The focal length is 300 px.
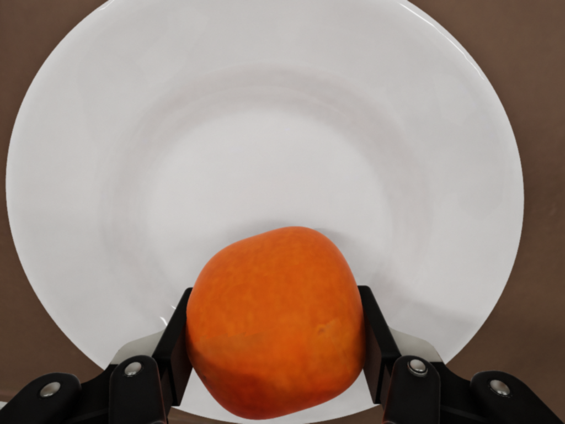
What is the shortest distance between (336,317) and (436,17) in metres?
0.130

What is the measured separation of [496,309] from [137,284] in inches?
8.46

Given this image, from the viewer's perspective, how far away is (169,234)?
0.163 metres

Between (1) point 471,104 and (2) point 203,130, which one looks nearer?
(1) point 471,104

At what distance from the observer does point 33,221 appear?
0.134m

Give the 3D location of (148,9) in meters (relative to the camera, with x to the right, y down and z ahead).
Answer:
(-0.045, -0.068, 0.101)

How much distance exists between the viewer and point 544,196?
0.159 metres

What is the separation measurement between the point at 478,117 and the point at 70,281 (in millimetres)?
195

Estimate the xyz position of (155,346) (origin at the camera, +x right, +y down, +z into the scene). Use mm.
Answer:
(-41, 43, 97)

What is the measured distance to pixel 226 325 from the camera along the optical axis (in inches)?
3.70

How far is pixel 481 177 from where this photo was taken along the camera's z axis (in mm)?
124

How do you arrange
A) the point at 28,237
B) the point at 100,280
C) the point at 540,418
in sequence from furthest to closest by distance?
the point at 100,280, the point at 28,237, the point at 540,418

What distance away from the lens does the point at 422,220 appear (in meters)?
0.146

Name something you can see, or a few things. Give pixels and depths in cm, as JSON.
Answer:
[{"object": "orange fruit", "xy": [295, 326], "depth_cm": 9.1}]

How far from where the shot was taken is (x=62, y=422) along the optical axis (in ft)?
0.244

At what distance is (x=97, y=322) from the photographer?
0.523 ft

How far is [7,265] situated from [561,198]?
31.4 cm
